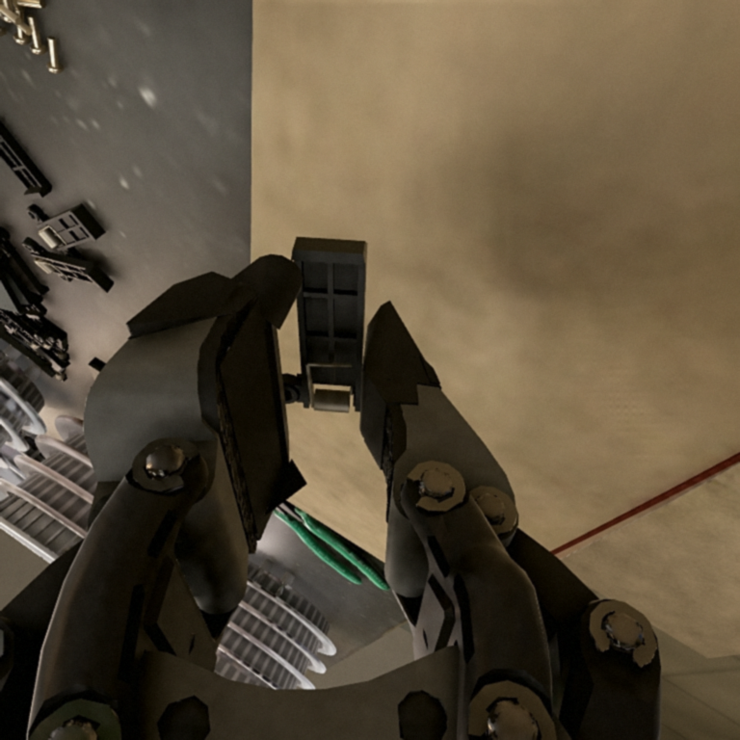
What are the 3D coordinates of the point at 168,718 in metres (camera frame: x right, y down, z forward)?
(-0.022, 0.038, 0.062)

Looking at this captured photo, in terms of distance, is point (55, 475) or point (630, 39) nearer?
point (630, 39)

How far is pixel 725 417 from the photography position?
0.139 m

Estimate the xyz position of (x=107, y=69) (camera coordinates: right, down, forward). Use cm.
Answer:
(-8.3, -9.5, 17.8)

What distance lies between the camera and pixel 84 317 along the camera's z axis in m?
0.343

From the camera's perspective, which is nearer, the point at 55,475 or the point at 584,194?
the point at 584,194

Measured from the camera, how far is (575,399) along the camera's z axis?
0.161 metres

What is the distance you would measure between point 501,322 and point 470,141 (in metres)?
0.051

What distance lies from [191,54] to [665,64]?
0.124 metres

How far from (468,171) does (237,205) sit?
0.322 feet

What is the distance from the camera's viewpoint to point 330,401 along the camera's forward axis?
14.2 cm

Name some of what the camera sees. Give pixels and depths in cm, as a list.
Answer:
- green pliers [313, 525]: 39.2 cm
- black spring clip [76, 224]: 25.2 cm

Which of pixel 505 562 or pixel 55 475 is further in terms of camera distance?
pixel 55 475

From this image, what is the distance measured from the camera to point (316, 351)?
0.135m

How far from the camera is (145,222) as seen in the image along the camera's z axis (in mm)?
231

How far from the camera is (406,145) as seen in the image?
128 millimetres

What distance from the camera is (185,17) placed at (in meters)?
0.150

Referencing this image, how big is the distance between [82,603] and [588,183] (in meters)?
0.111
